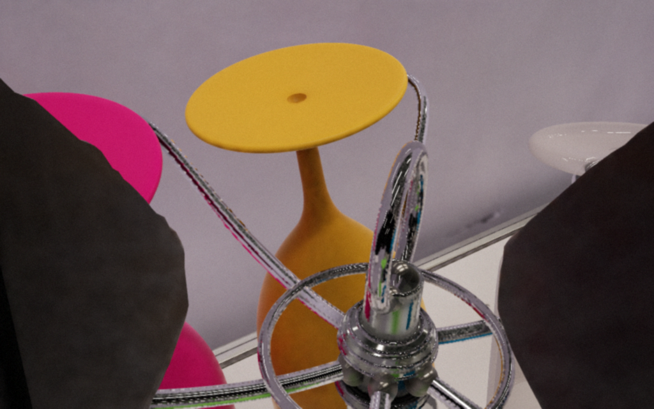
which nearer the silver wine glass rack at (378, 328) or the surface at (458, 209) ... the silver wine glass rack at (378, 328)
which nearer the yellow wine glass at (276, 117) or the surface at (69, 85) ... the yellow wine glass at (276, 117)
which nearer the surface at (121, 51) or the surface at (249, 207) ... the surface at (121, 51)
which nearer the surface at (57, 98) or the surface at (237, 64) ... the surface at (57, 98)
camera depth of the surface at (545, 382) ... 0.076 m
